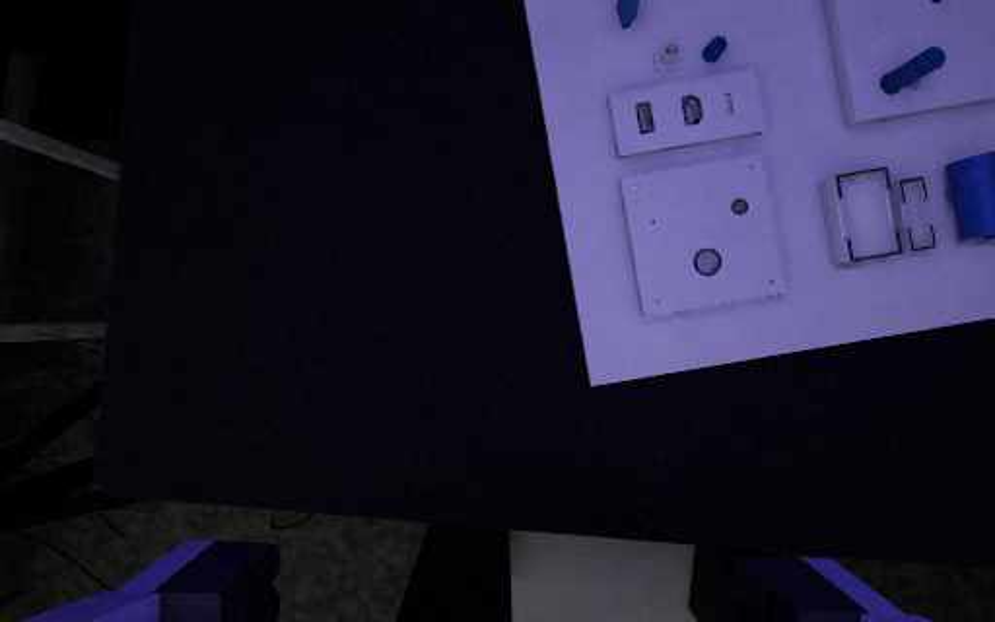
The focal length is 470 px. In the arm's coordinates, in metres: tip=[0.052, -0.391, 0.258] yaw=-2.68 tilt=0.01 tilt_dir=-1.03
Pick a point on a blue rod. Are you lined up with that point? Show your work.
Blue rod: at (933, 57)
Spot straight below the gripper: (502, 373)
Gap right in the picture ≈ 0.290 m
Gap up in the picture ≈ 0.231 m
Picture right, in the arm's axes = (cos(yaw), sin(yaw)) = (cos(-2.68), sin(-2.68)) = (-0.895, -0.445)
Picture up, in the arm's axes = (-sin(yaw), cos(yaw)) = (0.445, -0.895)
Move = gap right × picture right + gap up × picture up = 0.290 × (-0.895, -0.445) + 0.231 × (0.445, -0.895) = (-0.157, -0.336) m
Goal = tip + move = (0.052, -0.391) + (-0.157, -0.336) = (-0.105, -0.727) m
Length of the move = √((-0.157)² + (-0.336)²) = 0.371 m
Lined up (within 0.02 m)? 0.371 ≥ 0.02, so no
